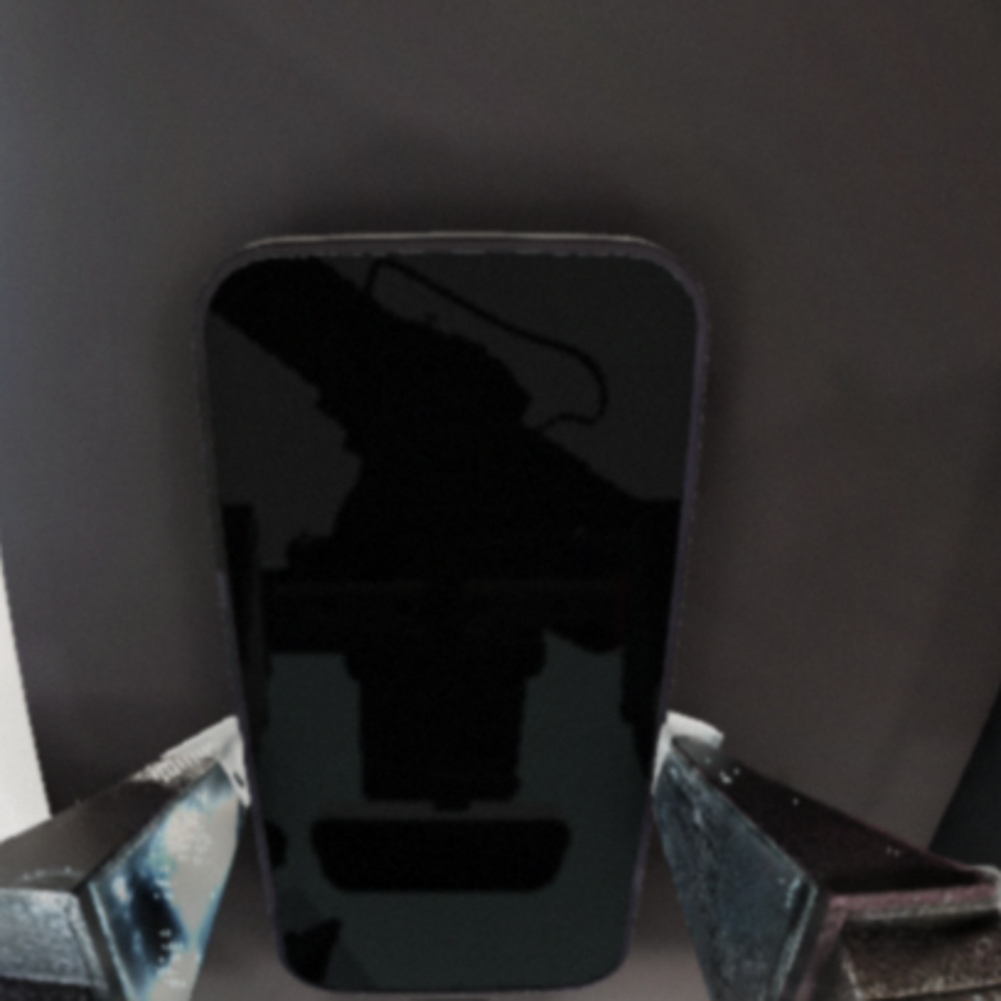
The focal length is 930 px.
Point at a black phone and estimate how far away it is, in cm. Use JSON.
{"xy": [470, 419], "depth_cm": 14.4}
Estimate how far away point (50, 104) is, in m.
0.13
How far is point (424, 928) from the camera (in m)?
0.20
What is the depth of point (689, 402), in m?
0.14
